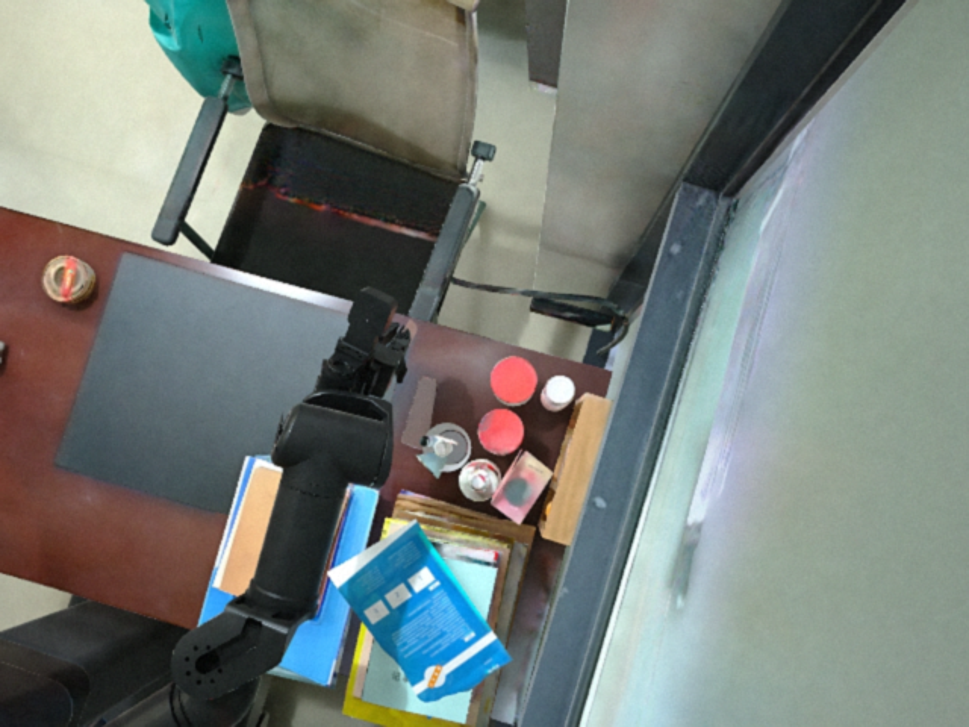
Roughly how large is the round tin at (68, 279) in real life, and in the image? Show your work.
Actual size ≈ 7.5 cm
Opposite edges: (58, 301), (78, 260)
Apparent size = √((78 − 58)² + (301 − 260)²) = 46 px
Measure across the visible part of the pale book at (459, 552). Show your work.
Actual size ≈ 8.1 cm
Opposite edges: (434, 548), (493, 559)
Apparent size = √((493 − 434)² + (559 − 548)²) = 60 px
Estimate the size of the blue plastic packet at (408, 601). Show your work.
Actual size ≈ 23.1 cm
Opposite edges: (370, 545), (470, 690)
Apparent size = √((470 − 370)² + (690 − 545)²) = 176 px
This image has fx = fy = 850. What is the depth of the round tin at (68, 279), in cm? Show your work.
Depth = focal length × actual size / apparent size = 850 × 7.5 / 46 = 138.6 cm
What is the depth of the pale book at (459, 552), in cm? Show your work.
Depth = focal length × actual size / apparent size = 850 × 8.1 / 60 = 114.8 cm
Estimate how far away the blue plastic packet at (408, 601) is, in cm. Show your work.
Depth = focal length × actual size / apparent size = 850 × 23.1 / 176 = 111.6 cm
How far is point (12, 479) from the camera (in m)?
1.431
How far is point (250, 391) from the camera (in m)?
1.432
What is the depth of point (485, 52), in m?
2.270
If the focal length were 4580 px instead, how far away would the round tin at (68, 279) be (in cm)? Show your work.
Depth = focal length × actual size / apparent size = 4580 × 7.5 / 46 = 746.7 cm
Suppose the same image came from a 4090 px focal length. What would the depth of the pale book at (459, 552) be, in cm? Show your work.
Depth = focal length × actual size / apparent size = 4090 × 8.1 / 60 = 552.1 cm
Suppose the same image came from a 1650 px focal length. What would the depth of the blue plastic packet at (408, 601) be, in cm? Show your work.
Depth = focal length × actual size / apparent size = 1650 × 23.1 / 176 = 216.6 cm
